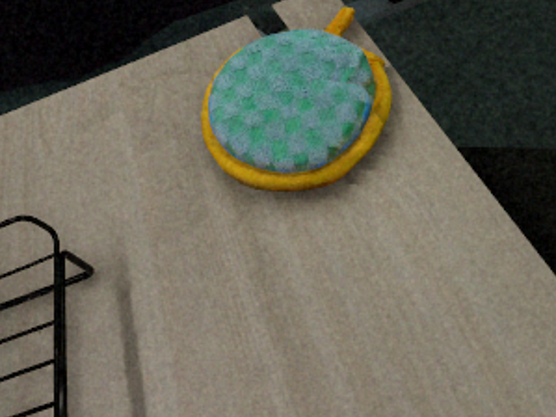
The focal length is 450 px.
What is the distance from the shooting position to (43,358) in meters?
0.256

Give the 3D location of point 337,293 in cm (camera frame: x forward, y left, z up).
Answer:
(24.6, -2.7, -3.8)

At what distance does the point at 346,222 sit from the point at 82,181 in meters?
0.181

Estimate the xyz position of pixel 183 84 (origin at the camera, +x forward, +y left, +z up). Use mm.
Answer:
(323, 76, 98)

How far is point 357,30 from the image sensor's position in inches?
12.47

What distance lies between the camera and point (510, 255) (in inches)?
9.50

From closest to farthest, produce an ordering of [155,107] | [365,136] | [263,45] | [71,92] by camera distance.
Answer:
[365,136], [263,45], [155,107], [71,92]

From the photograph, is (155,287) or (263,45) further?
(263,45)

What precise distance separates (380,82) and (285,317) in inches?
5.79

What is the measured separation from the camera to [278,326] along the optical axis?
244mm

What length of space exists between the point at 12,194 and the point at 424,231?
27.4 centimetres

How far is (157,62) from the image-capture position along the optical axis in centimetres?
33.8

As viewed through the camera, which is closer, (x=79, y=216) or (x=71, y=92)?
(x=79, y=216)

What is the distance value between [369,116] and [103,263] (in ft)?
0.598

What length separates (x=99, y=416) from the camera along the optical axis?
24.0 cm

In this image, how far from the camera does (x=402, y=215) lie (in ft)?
0.844

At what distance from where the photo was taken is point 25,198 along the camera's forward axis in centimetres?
30.3
